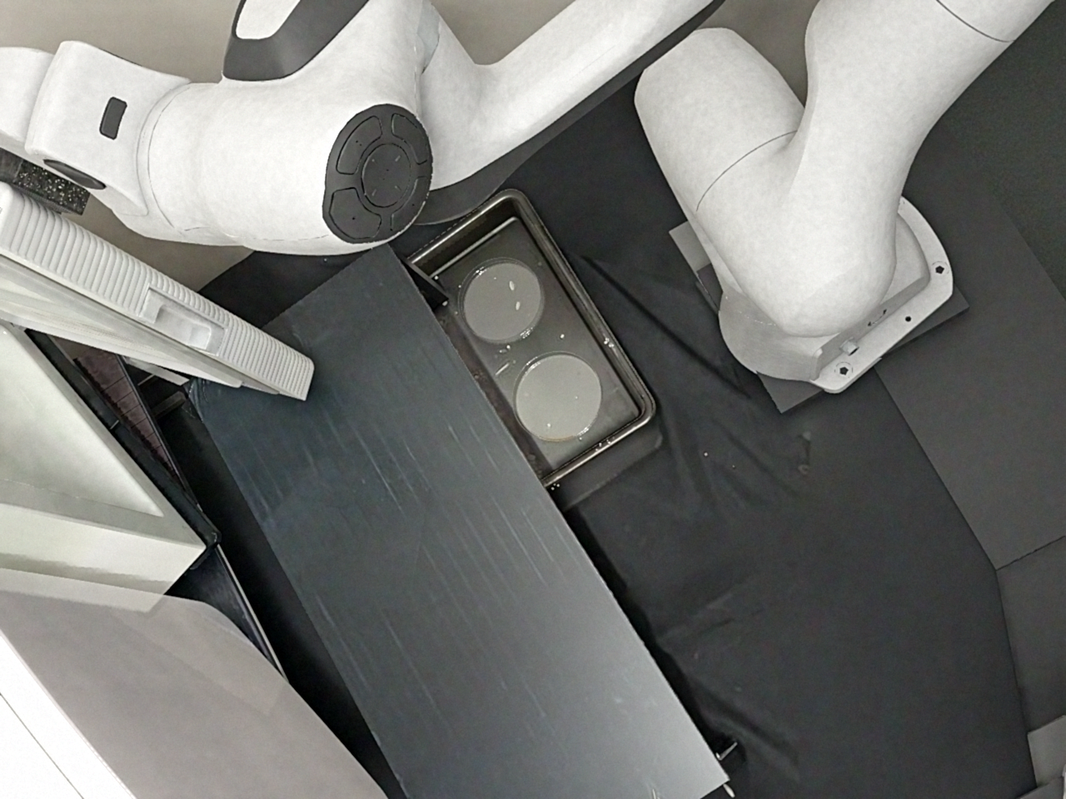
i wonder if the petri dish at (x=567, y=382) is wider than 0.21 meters No.
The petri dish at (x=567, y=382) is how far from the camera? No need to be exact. 1.3 meters from the camera.
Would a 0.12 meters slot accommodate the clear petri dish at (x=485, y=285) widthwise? Yes.
